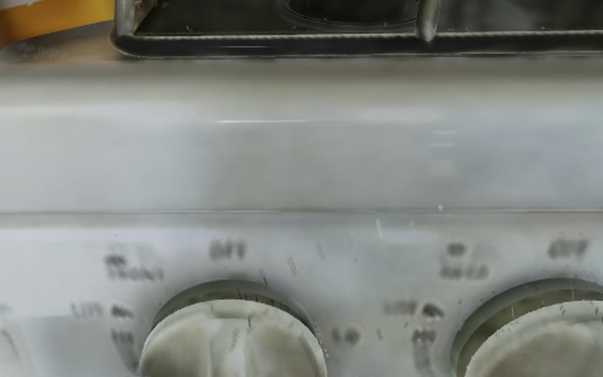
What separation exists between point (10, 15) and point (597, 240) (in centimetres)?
18.7

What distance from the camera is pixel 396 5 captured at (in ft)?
0.686

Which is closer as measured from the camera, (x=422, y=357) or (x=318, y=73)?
(x=318, y=73)

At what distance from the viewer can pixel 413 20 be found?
0.202 meters

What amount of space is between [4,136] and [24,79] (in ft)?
0.046

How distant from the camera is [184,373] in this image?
10.7cm

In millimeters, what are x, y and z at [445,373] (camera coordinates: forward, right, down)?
(136, 44, 57)

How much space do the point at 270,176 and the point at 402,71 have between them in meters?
0.039

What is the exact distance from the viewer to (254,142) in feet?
0.302

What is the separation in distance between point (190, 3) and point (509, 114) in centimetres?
17.3

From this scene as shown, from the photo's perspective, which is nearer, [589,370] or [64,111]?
[64,111]

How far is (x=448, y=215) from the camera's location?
0.107 meters

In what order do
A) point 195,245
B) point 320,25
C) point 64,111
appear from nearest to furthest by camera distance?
point 64,111
point 195,245
point 320,25

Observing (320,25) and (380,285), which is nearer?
(380,285)

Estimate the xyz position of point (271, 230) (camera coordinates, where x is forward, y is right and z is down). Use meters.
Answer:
(0.105, -0.008, 0.010)

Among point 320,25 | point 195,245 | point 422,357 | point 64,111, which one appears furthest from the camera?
point 320,25

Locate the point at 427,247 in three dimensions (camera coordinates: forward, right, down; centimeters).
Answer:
(11.2, 3.2, 1.5)

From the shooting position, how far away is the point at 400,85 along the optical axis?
9.3 centimetres

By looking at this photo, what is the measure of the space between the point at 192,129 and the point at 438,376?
4.29 inches

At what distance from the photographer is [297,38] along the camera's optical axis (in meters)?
0.131

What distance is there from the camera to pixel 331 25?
19.6 centimetres

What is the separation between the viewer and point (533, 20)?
209 mm

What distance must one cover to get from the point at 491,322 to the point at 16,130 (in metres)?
0.131
